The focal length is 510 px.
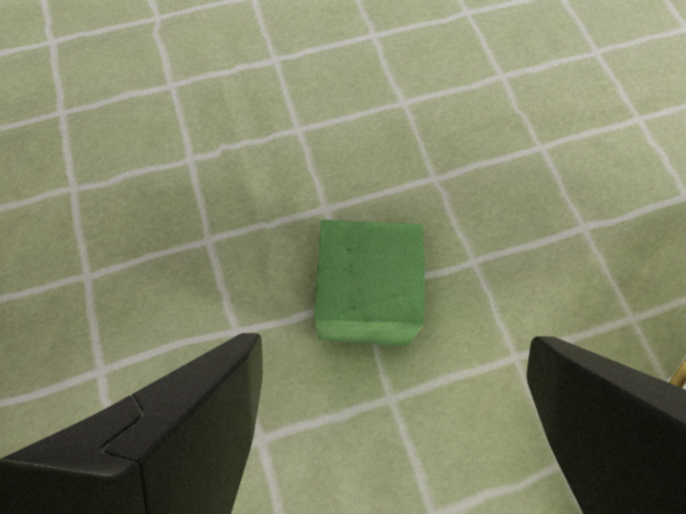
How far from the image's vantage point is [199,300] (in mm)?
191

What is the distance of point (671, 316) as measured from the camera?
19.1cm

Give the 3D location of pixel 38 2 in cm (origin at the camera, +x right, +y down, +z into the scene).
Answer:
(-14.4, -12.0, 24.2)

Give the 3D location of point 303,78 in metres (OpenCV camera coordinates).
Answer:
(-0.017, -0.080, 0.229)

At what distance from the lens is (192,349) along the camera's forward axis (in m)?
0.18

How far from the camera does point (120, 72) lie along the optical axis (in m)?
0.23

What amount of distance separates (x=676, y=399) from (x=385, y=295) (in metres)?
0.09

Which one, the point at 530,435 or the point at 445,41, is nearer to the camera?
the point at 530,435

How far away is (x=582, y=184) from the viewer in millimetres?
211

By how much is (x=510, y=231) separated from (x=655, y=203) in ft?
0.20

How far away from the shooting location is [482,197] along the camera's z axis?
0.684 feet

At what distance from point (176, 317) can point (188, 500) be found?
12.9 cm

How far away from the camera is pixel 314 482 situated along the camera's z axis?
6.69 inches

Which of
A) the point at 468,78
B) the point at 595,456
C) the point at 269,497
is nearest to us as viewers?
the point at 595,456

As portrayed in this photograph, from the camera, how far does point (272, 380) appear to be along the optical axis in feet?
0.59

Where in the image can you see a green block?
(358, 286)

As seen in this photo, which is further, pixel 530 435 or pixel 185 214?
pixel 185 214
